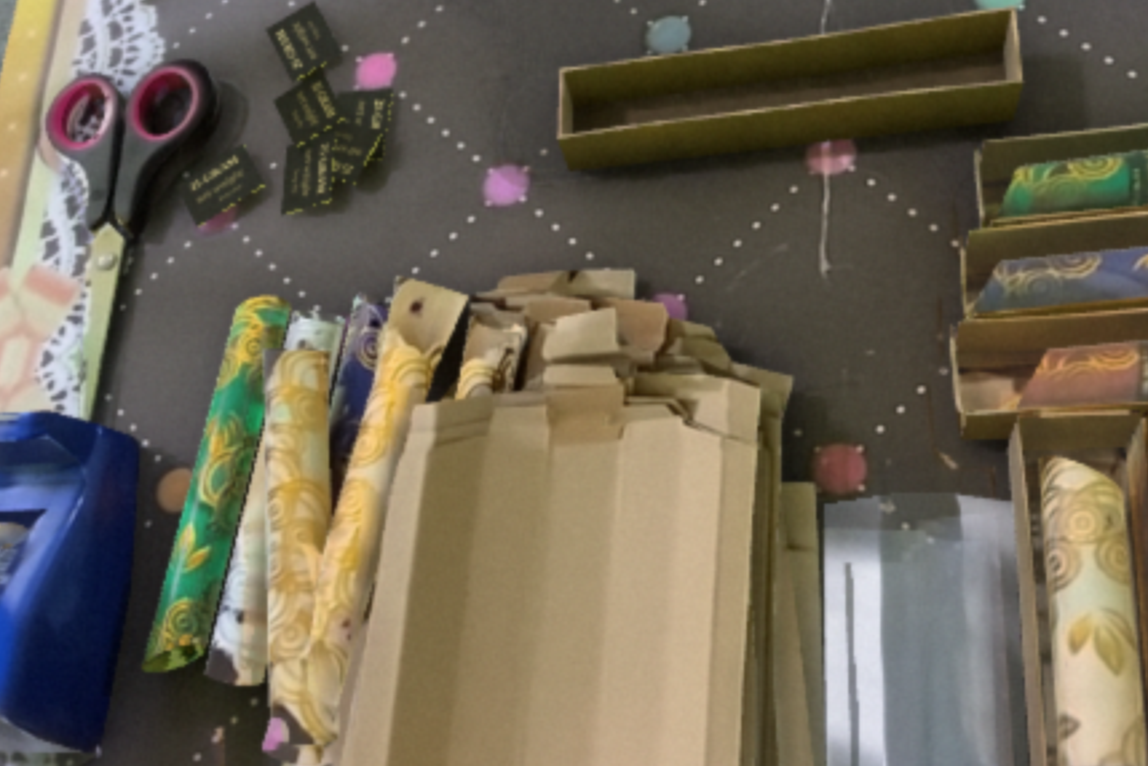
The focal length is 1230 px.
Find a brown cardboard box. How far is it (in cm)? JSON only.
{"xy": [804, 89], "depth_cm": 35.8}
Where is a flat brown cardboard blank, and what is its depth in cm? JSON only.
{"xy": [622, 743], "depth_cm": 29.3}
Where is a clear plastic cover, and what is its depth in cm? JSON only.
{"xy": [943, 561], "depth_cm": 29.5}
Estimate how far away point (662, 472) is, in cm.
31.1
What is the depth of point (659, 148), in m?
0.36
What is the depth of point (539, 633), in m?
0.31
